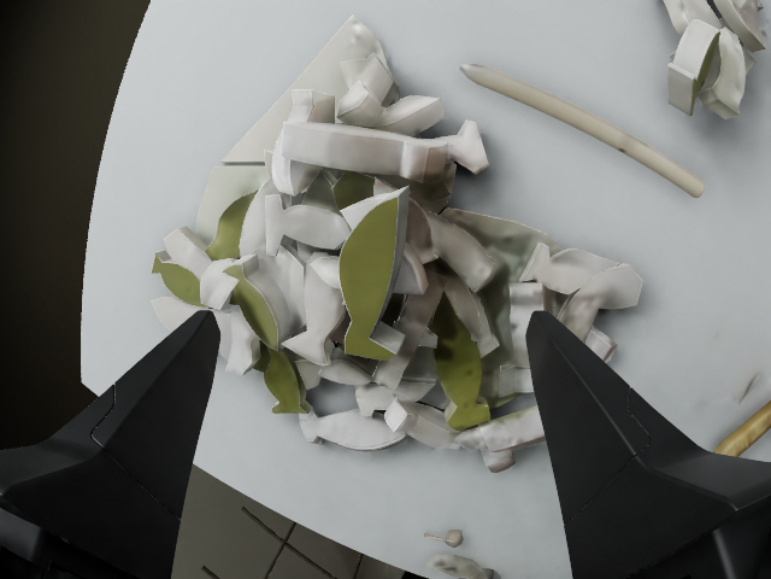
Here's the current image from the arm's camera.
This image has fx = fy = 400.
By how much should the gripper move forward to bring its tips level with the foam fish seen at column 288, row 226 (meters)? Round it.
0.06
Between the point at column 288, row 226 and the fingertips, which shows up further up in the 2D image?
the point at column 288, row 226
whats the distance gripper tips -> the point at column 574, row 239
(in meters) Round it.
0.11
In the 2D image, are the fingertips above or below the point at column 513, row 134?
below
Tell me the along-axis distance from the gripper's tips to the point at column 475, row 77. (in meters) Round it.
0.09
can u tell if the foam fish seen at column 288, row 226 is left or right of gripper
left
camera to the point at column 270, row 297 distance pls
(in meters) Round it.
0.15
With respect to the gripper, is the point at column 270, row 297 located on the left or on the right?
left
